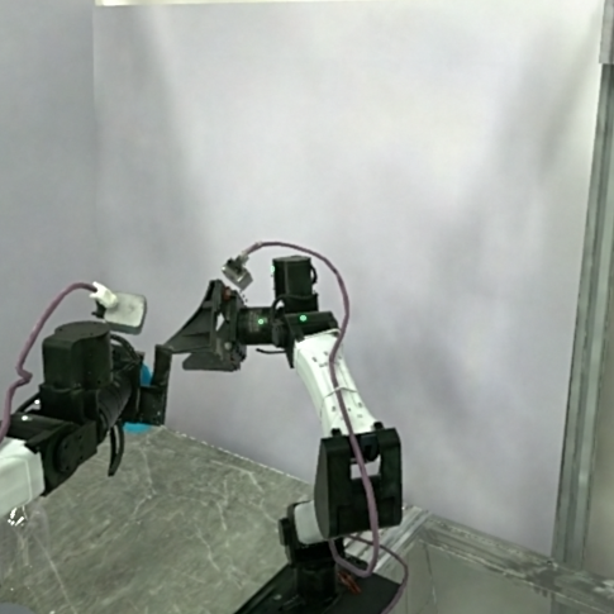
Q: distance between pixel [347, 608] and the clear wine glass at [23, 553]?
roughly 471 millimetres
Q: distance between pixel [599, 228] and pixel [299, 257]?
roughly 437 millimetres
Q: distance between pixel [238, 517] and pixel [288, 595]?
roughly 234 millimetres
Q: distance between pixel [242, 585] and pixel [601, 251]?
roughly 741 millimetres
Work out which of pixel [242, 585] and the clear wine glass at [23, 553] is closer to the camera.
The clear wine glass at [23, 553] is closest.
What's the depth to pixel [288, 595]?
Around 1182 millimetres.
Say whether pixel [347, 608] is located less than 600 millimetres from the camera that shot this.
no
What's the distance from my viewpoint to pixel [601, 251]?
Estimated at 1103 millimetres.
